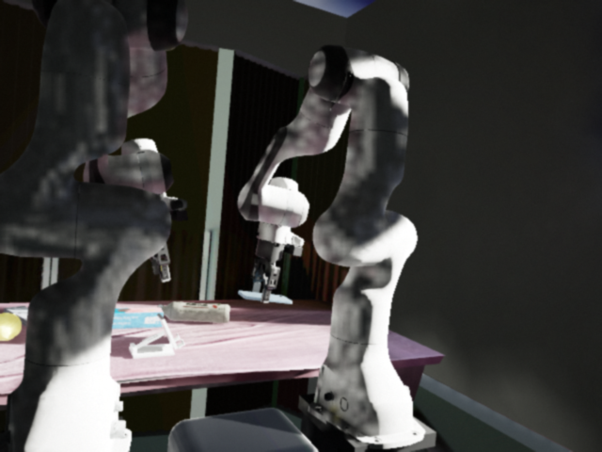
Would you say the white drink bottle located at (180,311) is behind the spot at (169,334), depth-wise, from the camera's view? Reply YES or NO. YES
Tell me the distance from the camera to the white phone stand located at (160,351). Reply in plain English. The depth is 44 in.
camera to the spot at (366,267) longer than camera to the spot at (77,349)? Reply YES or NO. YES
